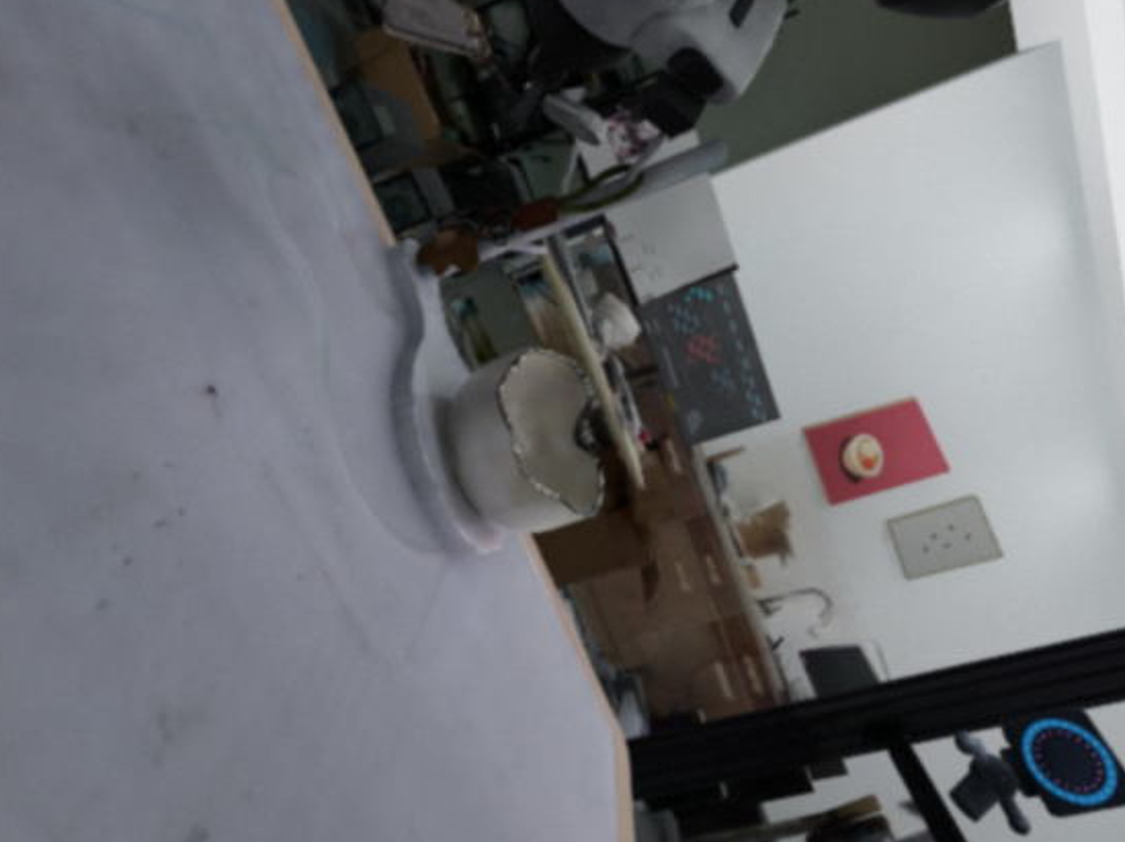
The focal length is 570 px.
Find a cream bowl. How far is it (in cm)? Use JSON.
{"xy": [492, 439], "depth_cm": 35.7}
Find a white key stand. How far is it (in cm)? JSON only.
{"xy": [412, 382], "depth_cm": 37.3}
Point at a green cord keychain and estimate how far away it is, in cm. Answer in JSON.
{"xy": [453, 250], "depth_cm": 44.2}
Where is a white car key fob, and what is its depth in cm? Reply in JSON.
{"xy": [410, 7], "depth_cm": 41.6}
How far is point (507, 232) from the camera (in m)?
0.441
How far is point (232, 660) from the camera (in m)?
0.195
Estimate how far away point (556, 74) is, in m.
0.345
